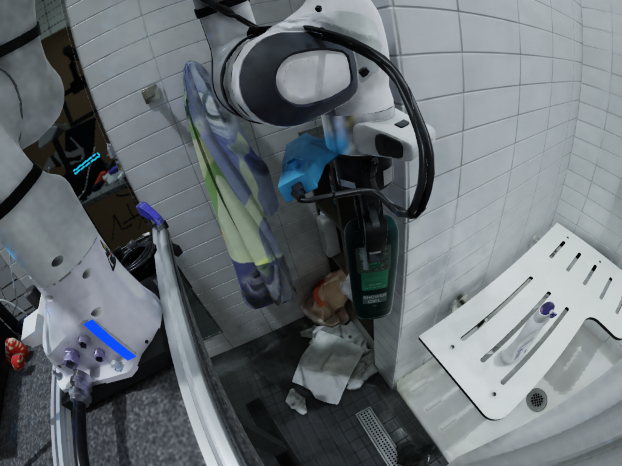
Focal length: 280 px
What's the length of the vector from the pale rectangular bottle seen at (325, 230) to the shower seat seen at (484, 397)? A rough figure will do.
32 inches
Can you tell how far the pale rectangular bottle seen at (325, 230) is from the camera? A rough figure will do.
43 inches
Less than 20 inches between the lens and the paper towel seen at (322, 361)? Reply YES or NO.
NO
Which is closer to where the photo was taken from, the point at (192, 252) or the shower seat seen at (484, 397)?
The shower seat seen at (484, 397)
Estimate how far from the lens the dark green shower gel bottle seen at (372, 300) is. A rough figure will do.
19 inches
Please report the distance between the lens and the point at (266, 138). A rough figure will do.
36 inches
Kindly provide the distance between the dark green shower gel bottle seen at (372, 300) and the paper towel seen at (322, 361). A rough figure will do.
32 inches
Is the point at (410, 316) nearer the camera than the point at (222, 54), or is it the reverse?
The point at (222, 54)
